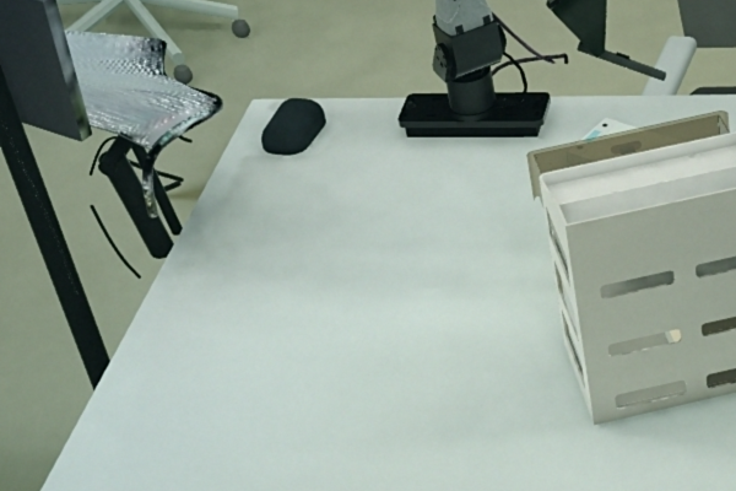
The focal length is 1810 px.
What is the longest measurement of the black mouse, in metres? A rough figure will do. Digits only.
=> 0.1
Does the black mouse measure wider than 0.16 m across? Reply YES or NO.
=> NO
